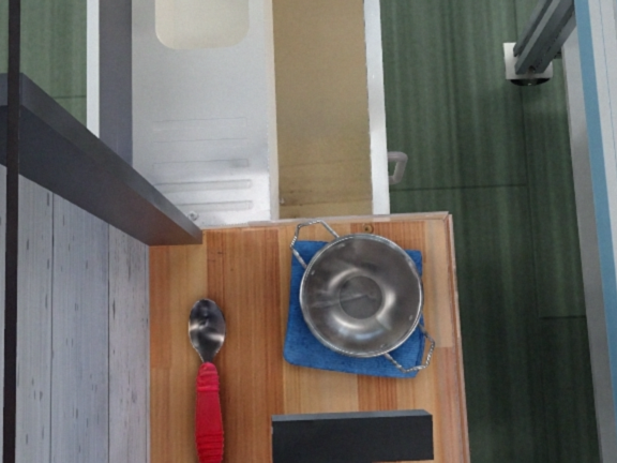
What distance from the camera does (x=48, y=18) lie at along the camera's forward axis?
128.8 cm

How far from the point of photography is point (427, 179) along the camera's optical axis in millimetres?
1227

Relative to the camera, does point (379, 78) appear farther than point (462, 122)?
No

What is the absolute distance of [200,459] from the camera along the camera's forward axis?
662mm

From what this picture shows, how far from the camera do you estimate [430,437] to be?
0.470 meters

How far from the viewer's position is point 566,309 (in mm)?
1191

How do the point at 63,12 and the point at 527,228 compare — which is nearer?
the point at 527,228

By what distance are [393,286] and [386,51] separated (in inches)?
26.09

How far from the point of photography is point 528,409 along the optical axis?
117.3cm

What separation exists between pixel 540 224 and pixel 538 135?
0.133 meters

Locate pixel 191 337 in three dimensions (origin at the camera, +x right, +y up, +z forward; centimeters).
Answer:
(-9.5, -8.6, 68.4)

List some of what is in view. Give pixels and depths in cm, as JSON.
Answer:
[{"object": "silver container", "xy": [381, 311], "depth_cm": 67.6}, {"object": "spoon", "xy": [207, 439], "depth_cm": 65.9}]

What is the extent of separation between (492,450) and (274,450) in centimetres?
77.9

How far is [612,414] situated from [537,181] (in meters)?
0.375

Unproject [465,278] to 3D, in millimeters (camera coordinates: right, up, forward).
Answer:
(227, -67, 1204)

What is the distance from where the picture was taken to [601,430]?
38.57 inches

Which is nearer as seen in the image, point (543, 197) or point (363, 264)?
point (363, 264)

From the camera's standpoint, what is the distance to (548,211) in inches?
47.71
